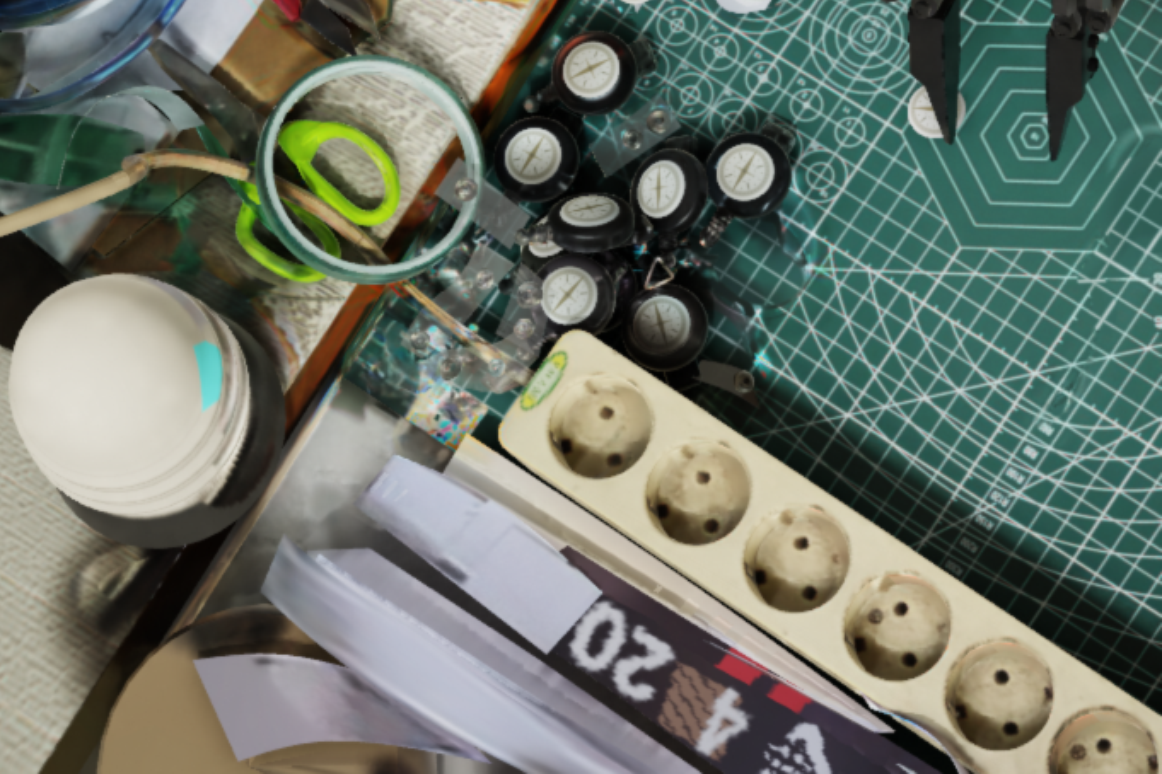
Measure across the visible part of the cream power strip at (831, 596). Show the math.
Real size ~ 5.4 cm
Endpoints: (795, 651), (878, 527)
Size in the image = sqrt((878 - 795)**2 + (651 - 527)**2) = 149 px
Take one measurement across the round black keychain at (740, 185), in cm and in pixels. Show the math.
Real size ~ 3.0 cm
Endpoints: (708, 181), (788, 191)
Size in the image = sqrt((788 - 708)**2 + (191 - 181)**2) = 81 px
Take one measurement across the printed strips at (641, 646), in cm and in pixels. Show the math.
Real size ~ 5.0 cm
Endpoints: (612, 690), (687, 579)
Size in the image = sqrt((687 - 612)**2 + (690 - 579)**2) = 134 px
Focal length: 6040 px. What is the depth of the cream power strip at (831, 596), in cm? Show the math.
Distance from the camera = focal length * real size / size in the image = 6040 * 5.4 / 149 = 218.9 cm
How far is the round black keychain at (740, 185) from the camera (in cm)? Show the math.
Distance from the camera = focal length * real size / size in the image = 6040 * 3.0 / 81 = 223.7 cm
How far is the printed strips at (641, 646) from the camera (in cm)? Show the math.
Distance from the camera = focal length * real size / size in the image = 6040 * 5.0 / 134 = 225.4 cm
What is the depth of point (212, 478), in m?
2.209
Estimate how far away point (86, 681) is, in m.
2.252
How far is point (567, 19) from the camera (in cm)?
230.6
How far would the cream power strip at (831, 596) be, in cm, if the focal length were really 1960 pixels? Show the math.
Distance from the camera = focal length * real size / size in the image = 1960 * 5.4 / 149 = 71.0 cm
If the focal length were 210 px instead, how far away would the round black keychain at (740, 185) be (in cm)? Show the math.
Distance from the camera = focal length * real size / size in the image = 210 * 3.0 / 81 = 7.8 cm
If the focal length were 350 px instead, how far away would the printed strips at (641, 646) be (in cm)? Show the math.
Distance from the camera = focal length * real size / size in the image = 350 * 5.0 / 134 = 13.1 cm
